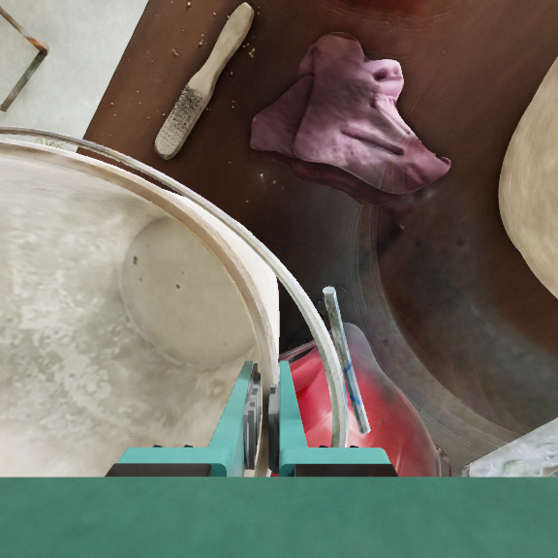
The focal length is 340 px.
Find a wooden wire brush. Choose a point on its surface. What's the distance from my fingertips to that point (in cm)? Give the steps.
Where the fingertips would meet: at (266, 385), depth: about 16.2 cm
Wooden wire brush: at (223, 46), depth: about 42.7 cm
Ahead = object depth - fingertip depth = 42.7 - 16.2 = 26.5 cm
Right of the fingertips: about -6.5 cm
Down from the fingertips: about -34.5 cm
Distance = sqrt(ahead^2 + right^2 + down^2) = sqrt(26.5^2 + (-6.5)^2 + (-34.5)^2) = 44.0 cm
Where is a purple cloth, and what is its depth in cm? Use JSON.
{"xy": [346, 109], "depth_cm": 39.3}
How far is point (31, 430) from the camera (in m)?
0.250
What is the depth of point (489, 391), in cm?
47.5
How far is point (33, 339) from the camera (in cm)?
27.2
